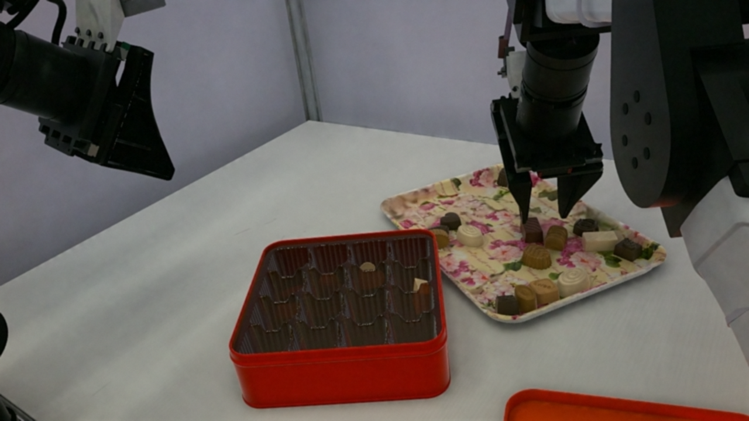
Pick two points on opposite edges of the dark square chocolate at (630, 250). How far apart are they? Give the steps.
Actual size ≈ 2.9 cm
Edges: (615, 244), (641, 255)
Apparent size = √((641 − 615)² + (255 − 244)²) = 28 px
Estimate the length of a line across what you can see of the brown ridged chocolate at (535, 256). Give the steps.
Actual size ≈ 3.1 cm
Edges: (523, 253), (551, 261)
Apparent size = √((551 − 523)² + (261 − 253)²) = 29 px
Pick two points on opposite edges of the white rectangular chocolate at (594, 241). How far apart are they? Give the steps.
Actual size ≈ 3.8 cm
Edges: (581, 242), (617, 240)
Apparent size = √((617 − 581)² + (242 − 240)²) = 36 px
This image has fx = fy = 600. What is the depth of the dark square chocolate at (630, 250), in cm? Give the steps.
Distance = focal length × actual size ÷ apparent size = 600 × 2.9 ÷ 28 = 62.1 cm
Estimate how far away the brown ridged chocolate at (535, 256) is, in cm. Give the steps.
Distance = focal length × actual size ÷ apparent size = 600 × 3.1 ÷ 29 = 64.1 cm
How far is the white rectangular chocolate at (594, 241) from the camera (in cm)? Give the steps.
Distance = focal length × actual size ÷ apparent size = 600 × 3.8 ÷ 36 = 63.3 cm
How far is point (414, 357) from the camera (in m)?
0.48
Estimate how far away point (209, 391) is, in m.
0.54
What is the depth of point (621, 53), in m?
0.25
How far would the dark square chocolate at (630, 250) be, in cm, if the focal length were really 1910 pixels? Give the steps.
Distance = focal length × actual size ÷ apparent size = 1910 × 2.9 ÷ 28 = 197.8 cm
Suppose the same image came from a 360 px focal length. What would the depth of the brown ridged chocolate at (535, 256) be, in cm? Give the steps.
Distance = focal length × actual size ÷ apparent size = 360 × 3.1 ÷ 29 = 38.5 cm
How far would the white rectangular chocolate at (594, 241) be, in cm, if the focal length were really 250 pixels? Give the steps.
Distance = focal length × actual size ÷ apparent size = 250 × 3.8 ÷ 36 = 26.4 cm
